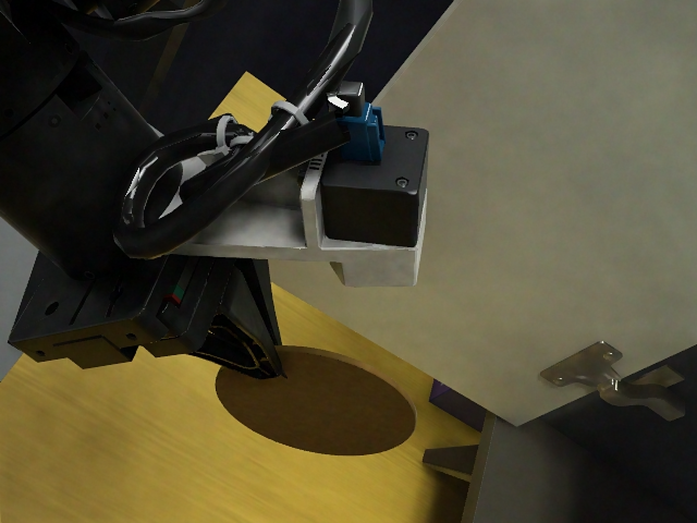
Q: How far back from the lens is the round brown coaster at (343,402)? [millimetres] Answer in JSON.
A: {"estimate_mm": 332}
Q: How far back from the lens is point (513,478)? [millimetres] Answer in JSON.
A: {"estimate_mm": 551}
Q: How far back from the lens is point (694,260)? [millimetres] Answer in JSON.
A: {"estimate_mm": 399}
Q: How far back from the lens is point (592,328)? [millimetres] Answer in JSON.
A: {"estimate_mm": 463}
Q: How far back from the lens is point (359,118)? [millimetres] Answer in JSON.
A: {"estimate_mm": 198}
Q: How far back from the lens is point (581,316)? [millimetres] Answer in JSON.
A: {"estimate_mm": 458}
